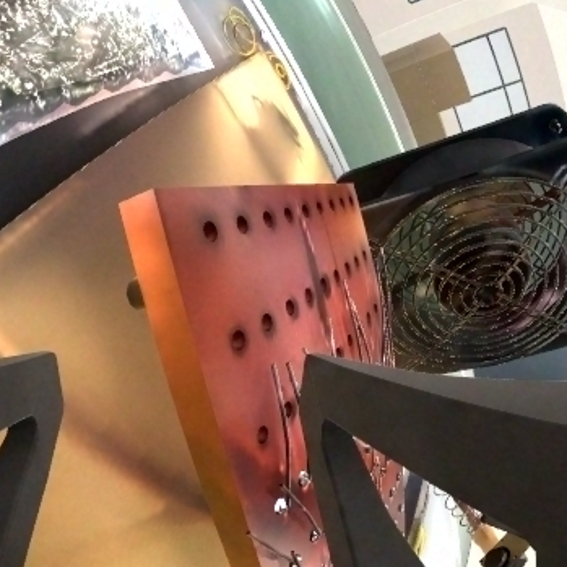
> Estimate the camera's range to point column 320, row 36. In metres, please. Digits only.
0.456
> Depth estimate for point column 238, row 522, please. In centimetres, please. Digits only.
10.2
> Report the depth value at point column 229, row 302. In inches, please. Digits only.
4.1
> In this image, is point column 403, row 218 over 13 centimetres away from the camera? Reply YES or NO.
YES
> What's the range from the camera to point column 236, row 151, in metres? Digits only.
0.193
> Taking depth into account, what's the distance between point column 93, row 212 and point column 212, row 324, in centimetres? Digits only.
5.7
